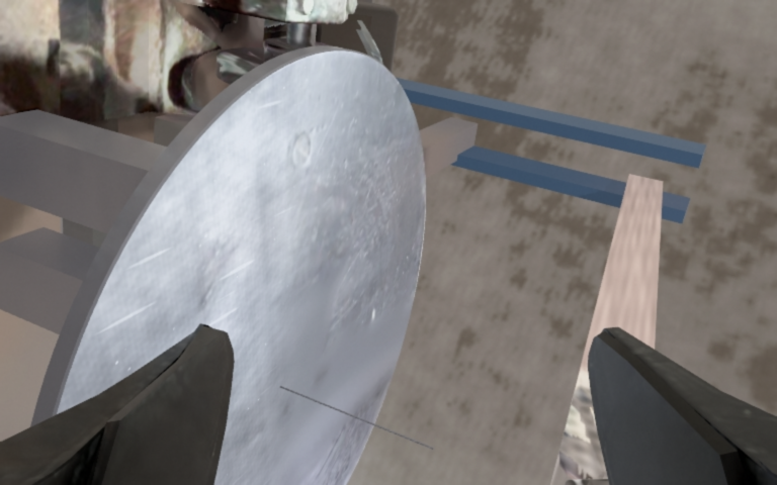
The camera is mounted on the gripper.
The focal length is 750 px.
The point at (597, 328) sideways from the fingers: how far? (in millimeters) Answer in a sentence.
In the left-right direction, the point at (597, 328) is displaced from the claw by 128 mm to the right.
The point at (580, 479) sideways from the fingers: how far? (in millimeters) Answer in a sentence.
In the left-right direction, the point at (580, 479) is displaced from the claw by 78 mm to the right.
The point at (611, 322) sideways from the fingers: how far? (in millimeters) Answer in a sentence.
In the left-right direction, the point at (611, 322) is displaced from the claw by 141 mm to the right.
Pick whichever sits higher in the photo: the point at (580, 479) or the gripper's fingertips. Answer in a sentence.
In the photo, the gripper's fingertips appear higher than the point at (580, 479).
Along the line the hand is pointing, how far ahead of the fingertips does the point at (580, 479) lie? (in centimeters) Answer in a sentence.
Counting only the direction the gripper points, the point at (580, 479) is ahead of the jaw tips by 4.9 cm.
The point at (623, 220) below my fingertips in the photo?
No.
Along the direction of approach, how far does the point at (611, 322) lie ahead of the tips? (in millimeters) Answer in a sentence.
In the gripper's forward direction, the gap from the tips to the point at (611, 322) measures 197 mm.
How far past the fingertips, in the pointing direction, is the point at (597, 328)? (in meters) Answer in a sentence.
To be level with the point at (597, 328), the gripper must still advance 0.187 m.
